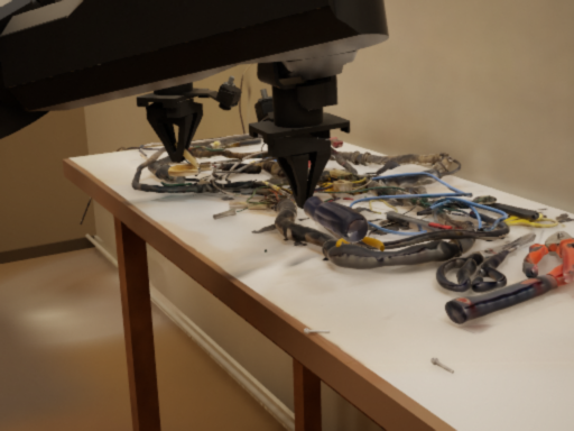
spatial distance the navy handled screwdriver at pixel (333, 218) to the orange handled combination pliers at pixel (566, 253) ... 27.4cm
more remote of the navy handled screwdriver at pixel (333, 218) and the spot at (142, 413) ... The spot at (142, 413)
the black handled scissors at pixel (490, 266) depth value ... 97.3cm
estimated depth of the wiring harness branch at pixel (363, 159) ... 150.6cm
range to the orange handled combination pliers at pixel (566, 253) ... 95.5cm
the spot at (86, 57) depth value ... 68.7cm
point-to-point distance the wiring harness branch at pixel (363, 159)–the spot at (211, 364) ... 126.4cm
